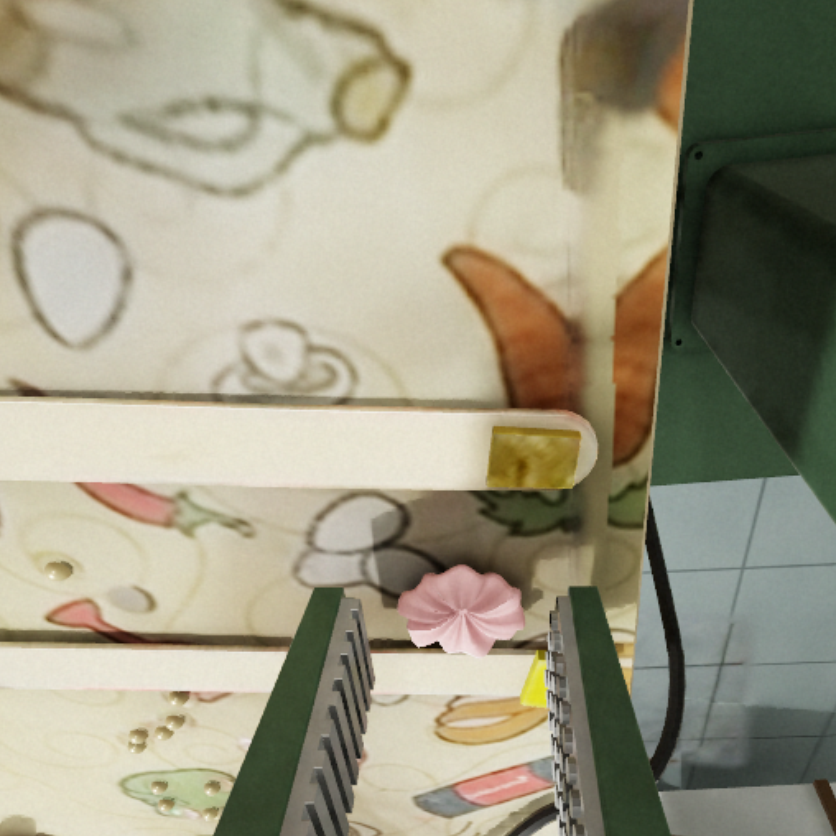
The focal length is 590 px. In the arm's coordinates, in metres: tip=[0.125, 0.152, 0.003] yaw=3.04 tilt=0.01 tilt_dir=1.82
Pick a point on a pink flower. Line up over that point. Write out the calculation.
Pink flower: pixel (471, 599)
Spot straight below the gripper: (459, 606)
Offset right in the image ~ 0.002 m
Offset up in the image ~ 0.002 m
Image right, in the arm's axes = (cos(yaw), sin(yaw)) = (cos(3.04), sin(3.04)) = (-0.995, 0.101)
Image up, in the arm's axes = (-sin(yaw), cos(yaw)) = (-0.101, -0.995)
Move = offset right * image right + offset up * image up = 0.002 * (-0.995, 0.101) + 0.002 * (-0.101, -0.995) = (-0.002, -0.002) m
New position = tip + move = (0.125, 0.152) + (-0.002, -0.002) = (0.123, 0.150) m
Length of the move = sqrt((-0.002)**2 + (-0.002)**2) = 0.003 m
Already lined up (within 0.02 m)? 0.003 < 0.02, so yes
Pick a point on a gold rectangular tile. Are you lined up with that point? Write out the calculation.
Gold rectangular tile: pixel (560, 448)
Spot straight below the gripper: (459, 606)
Offset right in the image ~ 0.016 m
Offset up in the image ~ 0.034 m
Image right, in the arm's axes = (cos(yaw), sin(yaw)) = (cos(3.04), sin(3.04)) = (-0.995, 0.101)
Image up, in the arm's axes = (-sin(yaw), cos(yaw)) = (-0.101, -0.995)
Move = offset right * image right + offset up * image up = 0.016 * (-0.995, 0.101) + 0.034 * (-0.101, -0.995) = (-0.019, -0.032) m
New position = tip + move = (0.125, 0.152) + (-0.019, -0.032) = (0.106, 0.120) m
Length of the move = sqrt((-0.019)**2 + (-0.032)**2) = 0.037 m
Lined up (within 0.02 m)? 0.037 >= 0.02, so no
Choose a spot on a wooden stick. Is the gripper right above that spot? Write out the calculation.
Wooden stick: pixel (109, 427)
Spot straight below the gripper: (459, 606)
Offset right in the image ~ -0.052 m
Offset up in the image ~ 0.036 m
Image right, in the arm's axes = (cos(yaw), sin(yaw)) = (cos(3.04), sin(3.04)) = (-0.995, 0.101)
Image up, in the arm's axes = (-sin(yaw), cos(yaw)) = (-0.101, -0.995)
Move = offset right * image right + offset up * image up = -0.052 * (-0.995, 0.101) + 0.036 * (-0.101, -0.995) = (0.048, -0.041) m
New position = tip + move = (0.125, 0.152) + (0.048, -0.041) = (0.173, 0.111) m
Length of the move = sqrt(0.048**2 + (-0.041)**2) = 0.063 m
Lined up (within 0.02 m)? 0.063 >= 0.02, so no
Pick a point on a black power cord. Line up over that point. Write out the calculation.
Black power cord: pixel (668, 734)
Spot straight below the gripper: (459, 606)
Offset right in the image ~ 0.053 m
Offset up in the image ~ -0.065 m
Image right, in the arm's axes = (cos(yaw), sin(yaw)) = (cos(3.04), sin(3.04)) = (-0.995, 0.101)
Image up, in the arm's axes = (-sin(yaw), cos(yaw)) = (-0.101, -0.995)
Move = offset right * image right + offset up * image up = 0.053 * (-0.995, 0.101) + (-0.065) * (-0.101, -0.995) = (-0.046, 0.070) m
New position = tip + move = (0.125, 0.152) + (-0.046, 0.070) = (0.079, 0.222) m
Length of the move = sqrt((-0.046)**2 + 0.070**2) = 0.084 m
Already lined up (within 0.02 m)? 0.084 >= 0.02, so no
